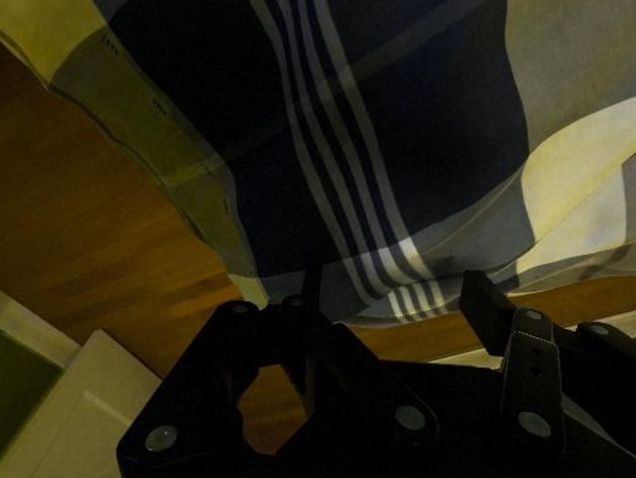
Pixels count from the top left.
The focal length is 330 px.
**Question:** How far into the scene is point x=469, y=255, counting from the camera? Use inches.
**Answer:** 7.1

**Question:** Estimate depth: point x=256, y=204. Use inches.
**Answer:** 7.5

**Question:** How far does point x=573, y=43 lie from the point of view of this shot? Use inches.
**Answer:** 4.7

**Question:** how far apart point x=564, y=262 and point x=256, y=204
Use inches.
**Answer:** 8.6

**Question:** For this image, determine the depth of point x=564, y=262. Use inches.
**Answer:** 9.1

